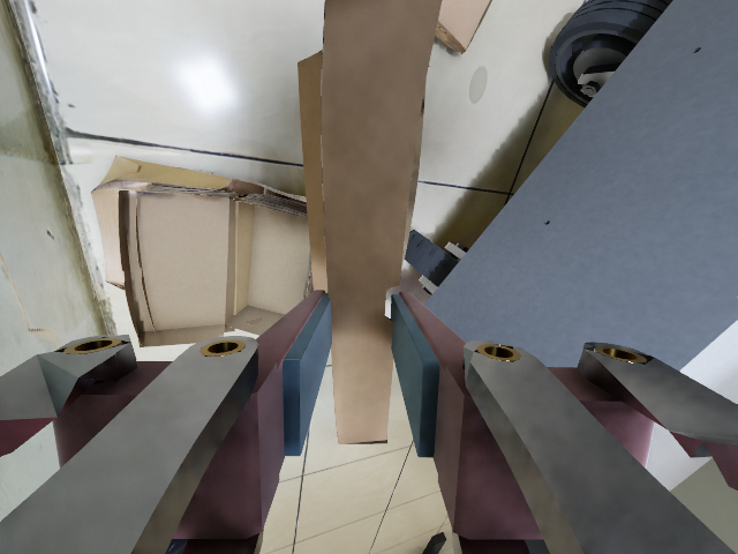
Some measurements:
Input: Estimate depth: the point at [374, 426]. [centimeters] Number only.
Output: 14
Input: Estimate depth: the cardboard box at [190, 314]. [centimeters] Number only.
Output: 37
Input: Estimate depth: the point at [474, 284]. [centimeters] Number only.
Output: 30
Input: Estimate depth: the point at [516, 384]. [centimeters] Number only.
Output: 3
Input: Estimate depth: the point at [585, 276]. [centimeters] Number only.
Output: 23
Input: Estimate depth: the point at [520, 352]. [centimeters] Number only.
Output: 4
